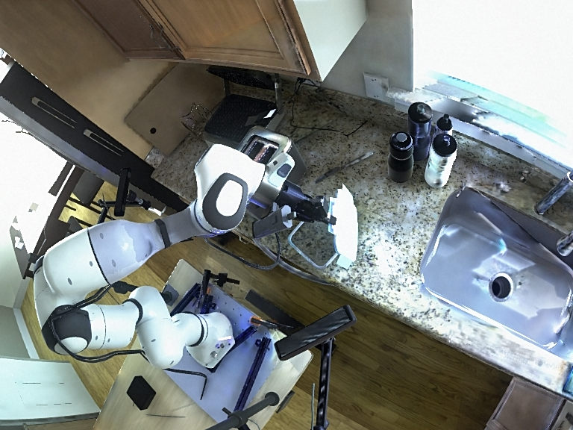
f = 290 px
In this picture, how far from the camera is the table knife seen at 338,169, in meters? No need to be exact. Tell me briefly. 1.03 metres or so.
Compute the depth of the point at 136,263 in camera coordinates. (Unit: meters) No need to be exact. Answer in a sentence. The camera is 0.46 metres from the point at 136,263.
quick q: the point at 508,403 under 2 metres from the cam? Yes.
